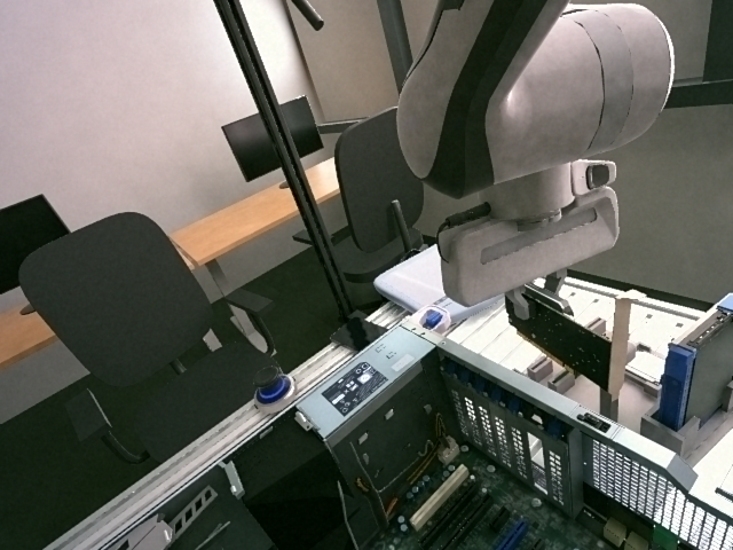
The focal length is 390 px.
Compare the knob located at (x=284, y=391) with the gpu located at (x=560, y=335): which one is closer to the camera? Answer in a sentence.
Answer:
Comparing the knob located at (x=284, y=391) with the gpu located at (x=560, y=335), the nearer to the camera is the gpu.
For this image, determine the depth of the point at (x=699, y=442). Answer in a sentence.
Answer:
In this image, the depth of the point at (x=699, y=442) is roughly 426 mm.
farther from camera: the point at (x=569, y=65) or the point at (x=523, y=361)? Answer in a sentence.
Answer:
Comparing the point at (x=569, y=65) with the point at (x=523, y=361), the object at greater depth is the point at (x=523, y=361).
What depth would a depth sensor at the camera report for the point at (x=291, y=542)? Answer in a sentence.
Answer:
The range from the camera to the point at (x=291, y=542) is 385 mm.
